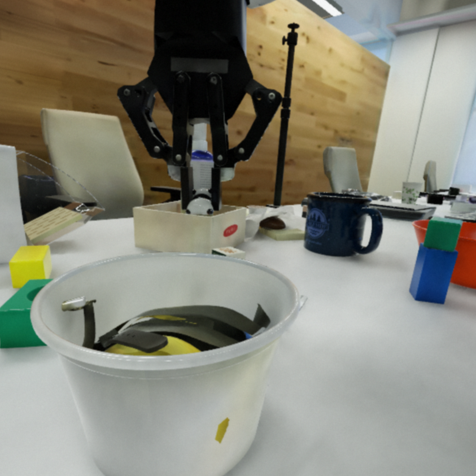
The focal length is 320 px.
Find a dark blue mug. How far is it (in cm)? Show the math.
Location: (334, 223)
Endpoints: (305, 222), (383, 228)
Size in pixels = √((383 − 305)² + (228 − 222)²) = 78 px
Real size ≈ 11.9 cm
Depth = focal length × real size ÷ size in pixels = 320 × 11.9 ÷ 78 = 48.8 cm
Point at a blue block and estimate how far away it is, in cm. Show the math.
Location: (428, 264)
Endpoints: (426, 301), (438, 249)
Size in pixels = √((438 − 426)² + (301 − 249)²) = 53 px
Real size ≈ 5.9 cm
Depth = focal length × real size ÷ size in pixels = 320 × 5.9 ÷ 53 = 35.6 cm
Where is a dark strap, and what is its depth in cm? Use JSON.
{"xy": [138, 339], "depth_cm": 11.4}
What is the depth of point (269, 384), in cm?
20.6
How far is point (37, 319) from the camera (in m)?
0.114
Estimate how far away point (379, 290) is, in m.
0.379
